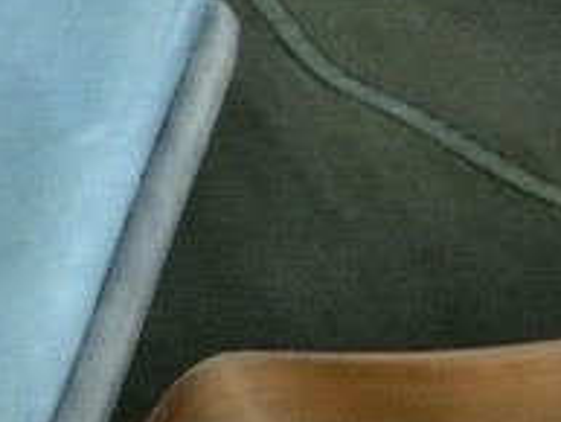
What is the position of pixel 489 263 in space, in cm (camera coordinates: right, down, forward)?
(23.5, 5.9, 141.8)

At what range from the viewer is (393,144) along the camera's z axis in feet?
5.01

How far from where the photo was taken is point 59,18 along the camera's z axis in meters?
0.41

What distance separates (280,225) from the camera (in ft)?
4.44

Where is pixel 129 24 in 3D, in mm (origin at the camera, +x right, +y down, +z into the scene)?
(-49, -60, 395)

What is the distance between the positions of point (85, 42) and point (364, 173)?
3.554 ft

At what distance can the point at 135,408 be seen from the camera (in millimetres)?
1110

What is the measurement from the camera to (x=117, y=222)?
0.34 meters

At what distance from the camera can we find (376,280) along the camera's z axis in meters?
1.34

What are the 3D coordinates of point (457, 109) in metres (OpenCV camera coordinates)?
(0.229, -0.132, 1.626)

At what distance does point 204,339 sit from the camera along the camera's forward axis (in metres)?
1.20

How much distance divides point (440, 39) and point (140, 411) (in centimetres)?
83.4

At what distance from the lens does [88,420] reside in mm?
305

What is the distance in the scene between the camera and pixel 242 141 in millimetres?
1438
